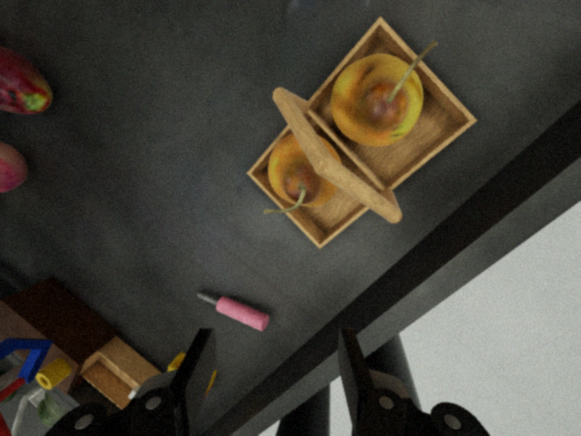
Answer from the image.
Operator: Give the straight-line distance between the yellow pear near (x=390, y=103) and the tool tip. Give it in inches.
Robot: 6.5 inches.
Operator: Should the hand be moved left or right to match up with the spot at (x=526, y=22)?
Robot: Right.
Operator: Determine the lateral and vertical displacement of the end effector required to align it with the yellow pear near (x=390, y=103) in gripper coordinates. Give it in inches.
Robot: Right 3.0 inches, up 5.1 inches.
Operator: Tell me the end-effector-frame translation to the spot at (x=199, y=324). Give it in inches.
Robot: Left 5.7 inches, down 7.0 inches, forward 10.1 inches.
